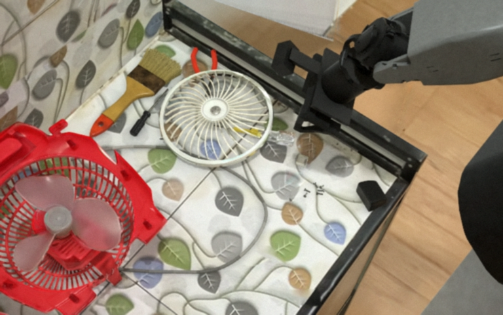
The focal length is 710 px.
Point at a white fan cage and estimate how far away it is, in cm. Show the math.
Position in the image: (217, 106)
Endpoints: (158, 118), (273, 118)
Apparent span = 273 - 158 = 115 px
Physical span ~ 19.3 cm
Distance = focal length * physical span / apparent span = 710 * 19.3 / 115 = 119.2 cm
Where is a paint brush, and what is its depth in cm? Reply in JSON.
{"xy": [154, 77], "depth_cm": 123.7}
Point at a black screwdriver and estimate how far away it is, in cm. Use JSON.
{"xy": [136, 130], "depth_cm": 118.0}
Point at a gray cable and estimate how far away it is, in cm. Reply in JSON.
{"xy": [253, 187], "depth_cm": 114.4}
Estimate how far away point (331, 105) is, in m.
1.014
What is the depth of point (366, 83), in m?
0.969
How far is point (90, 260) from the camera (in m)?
1.019
